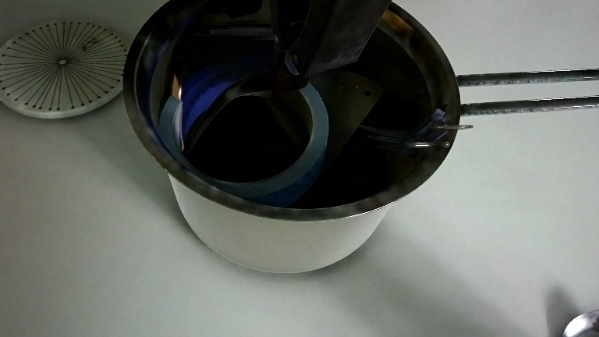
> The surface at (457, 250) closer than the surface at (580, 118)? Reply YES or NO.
YES.
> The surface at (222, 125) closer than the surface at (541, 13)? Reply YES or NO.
YES.
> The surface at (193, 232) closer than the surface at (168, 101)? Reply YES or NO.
NO.
